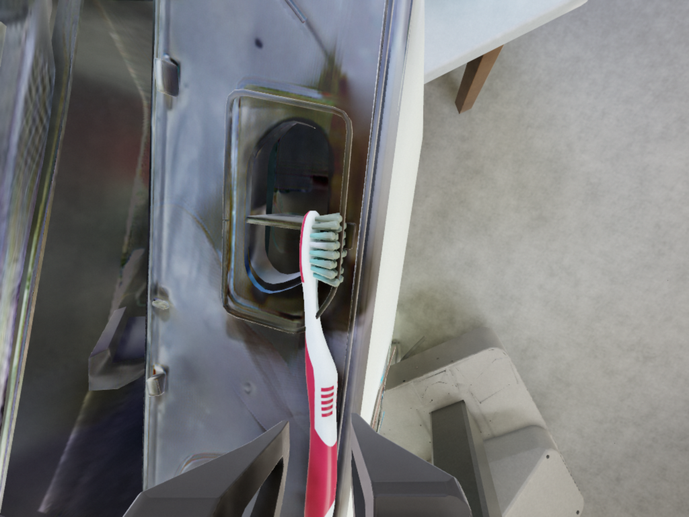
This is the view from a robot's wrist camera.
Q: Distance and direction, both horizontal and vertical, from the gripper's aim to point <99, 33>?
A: 14.5 centimetres left, 20.0 centimetres up
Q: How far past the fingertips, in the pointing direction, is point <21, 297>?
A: 2.6 centimetres
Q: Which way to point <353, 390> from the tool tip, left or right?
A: right
